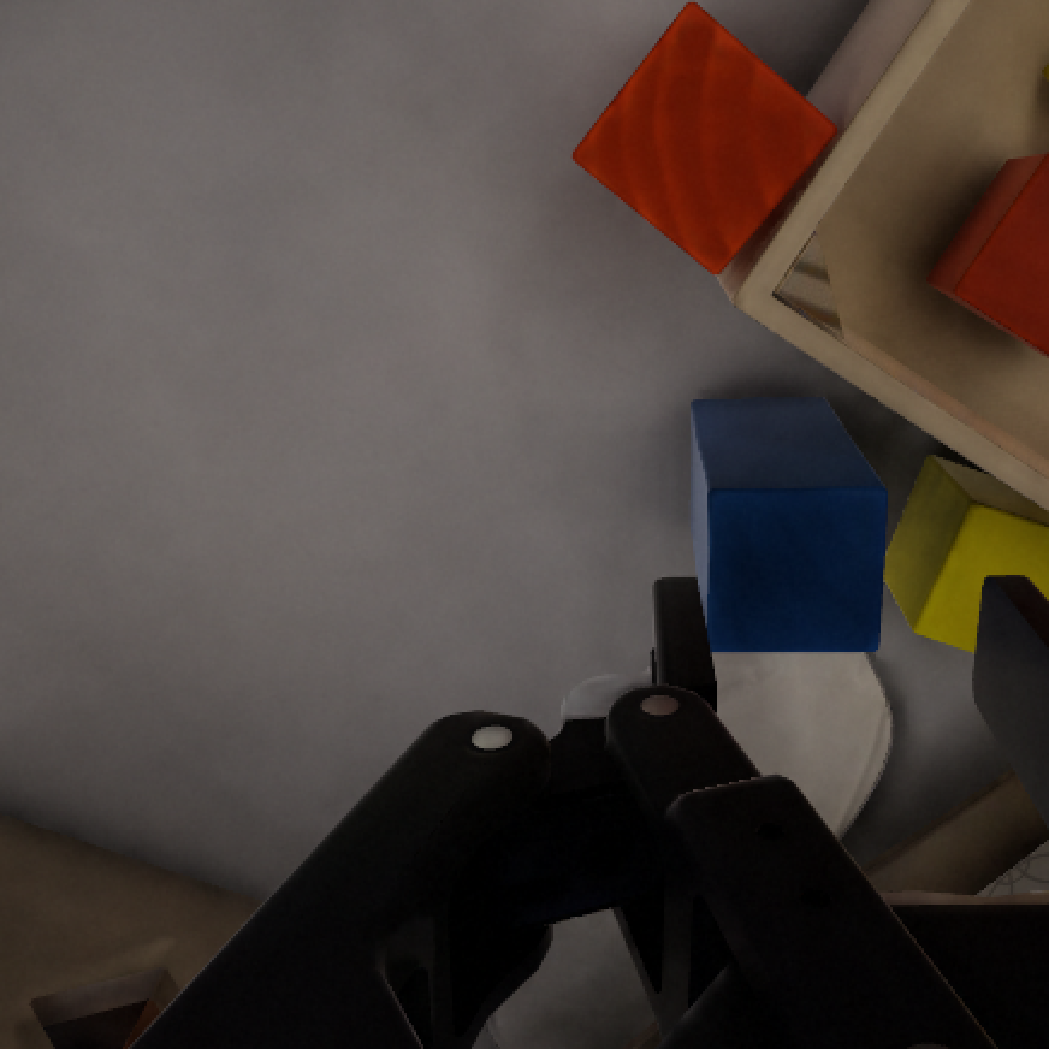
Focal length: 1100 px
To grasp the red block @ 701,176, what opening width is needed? 29 mm.
